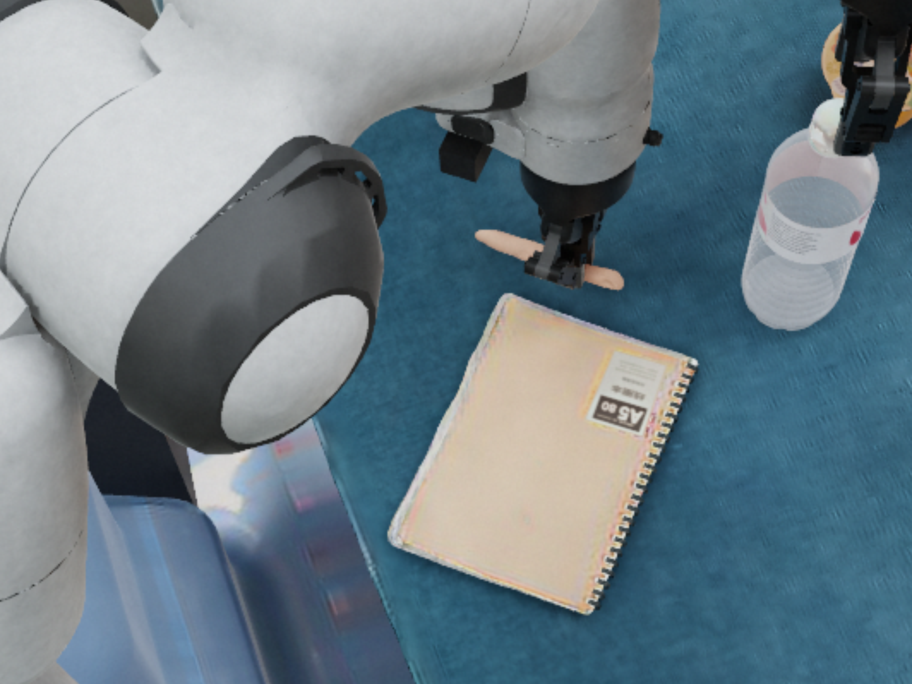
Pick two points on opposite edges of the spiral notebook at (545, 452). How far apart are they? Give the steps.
True span ≈ 15.1 cm
Edge pixels: (445, 412), (642, 492)
Apparent span = √((642 − 445)² + (492 − 412)²) = 213 px
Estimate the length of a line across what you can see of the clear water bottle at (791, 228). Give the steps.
True span ≈ 6.7 cm
Edge pixels: (756, 217), (855, 250)
Apparent span = √((855 − 756)² + (250 − 217)²) = 104 px
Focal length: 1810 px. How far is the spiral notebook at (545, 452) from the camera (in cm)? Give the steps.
Depth = focal length × true span / apparent span = 1810 × 15.1 / 213 = 128.3 cm
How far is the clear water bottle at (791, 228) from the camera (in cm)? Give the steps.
Depth = focal length × true span / apparent span = 1810 × 6.7 / 104 = 116.6 cm
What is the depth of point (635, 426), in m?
1.279
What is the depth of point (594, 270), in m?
1.298
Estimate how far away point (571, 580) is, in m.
1.240
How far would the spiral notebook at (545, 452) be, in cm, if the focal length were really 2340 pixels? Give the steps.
Depth = focal length × true span / apparent span = 2340 × 15.1 / 213 = 165.9 cm
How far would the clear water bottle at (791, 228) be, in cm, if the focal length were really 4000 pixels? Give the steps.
Depth = focal length × true span / apparent span = 4000 × 6.7 / 104 = 257.7 cm
